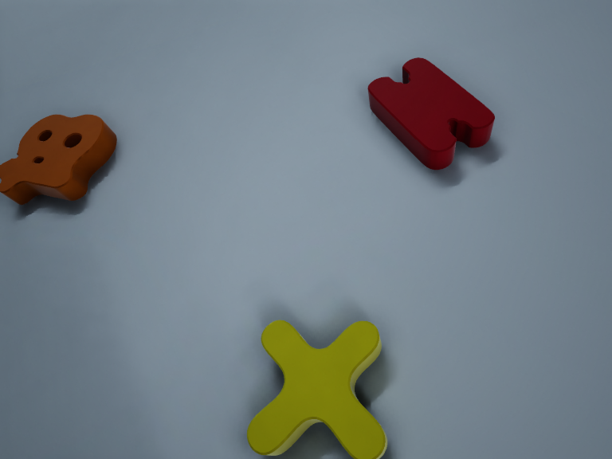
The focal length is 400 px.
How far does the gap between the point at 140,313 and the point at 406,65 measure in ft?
0.336

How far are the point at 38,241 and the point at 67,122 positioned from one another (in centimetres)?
4.4

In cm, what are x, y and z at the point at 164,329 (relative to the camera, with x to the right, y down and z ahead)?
(-3.6, 2.6, 10.3)

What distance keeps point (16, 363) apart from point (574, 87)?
169mm

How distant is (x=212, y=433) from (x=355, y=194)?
0.068 metres

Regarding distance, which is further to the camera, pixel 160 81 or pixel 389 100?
pixel 160 81

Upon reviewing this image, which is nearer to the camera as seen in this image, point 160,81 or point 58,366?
point 58,366

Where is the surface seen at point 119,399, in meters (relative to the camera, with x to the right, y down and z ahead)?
(-0.045, 0.041, 0.097)

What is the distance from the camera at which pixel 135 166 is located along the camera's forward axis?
0.136 meters

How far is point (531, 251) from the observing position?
0.092 m

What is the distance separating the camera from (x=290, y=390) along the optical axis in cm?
8.1

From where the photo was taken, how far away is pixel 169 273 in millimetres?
112

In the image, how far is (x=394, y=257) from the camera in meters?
0.099

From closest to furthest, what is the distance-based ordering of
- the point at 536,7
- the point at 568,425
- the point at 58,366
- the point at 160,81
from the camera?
the point at 568,425
the point at 58,366
the point at 536,7
the point at 160,81

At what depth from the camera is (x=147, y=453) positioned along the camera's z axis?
0.294 feet

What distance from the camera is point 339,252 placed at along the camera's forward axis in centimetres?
10.3

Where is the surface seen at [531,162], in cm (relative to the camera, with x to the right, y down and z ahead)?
(5.8, -1.7, 10.3)

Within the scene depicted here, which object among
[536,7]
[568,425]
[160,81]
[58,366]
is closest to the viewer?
[568,425]

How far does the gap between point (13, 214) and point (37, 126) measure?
0.033m

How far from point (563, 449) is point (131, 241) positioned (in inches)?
4.53

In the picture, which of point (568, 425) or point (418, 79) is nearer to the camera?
point (568, 425)

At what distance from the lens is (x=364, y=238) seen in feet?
0.339

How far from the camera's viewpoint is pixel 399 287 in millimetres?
95
